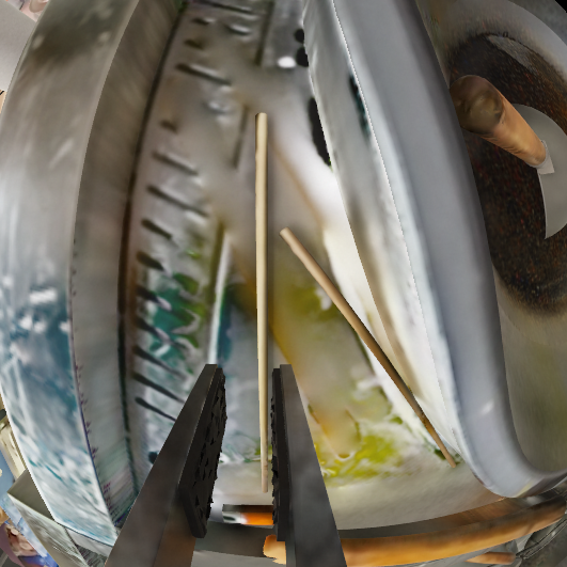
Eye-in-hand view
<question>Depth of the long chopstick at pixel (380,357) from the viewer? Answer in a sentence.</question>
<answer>In this image, the depth of the long chopstick at pixel (380,357) is roughly 0.164 meters.</answer>
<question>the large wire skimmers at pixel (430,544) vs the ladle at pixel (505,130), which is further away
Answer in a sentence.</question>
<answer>Comparing the ladle at pixel (505,130) and the large wire skimmers at pixel (430,544), the more distant object is the large wire skimmers.</answer>
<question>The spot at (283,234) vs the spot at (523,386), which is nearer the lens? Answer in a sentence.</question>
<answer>Looking at the spot at (283,234) and the spot at (523,386), the camera sits closer to the spot at (283,234).</answer>
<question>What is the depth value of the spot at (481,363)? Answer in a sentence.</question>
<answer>In this image, the depth of the spot at (481,363) is roughly 0.104 meters.</answer>
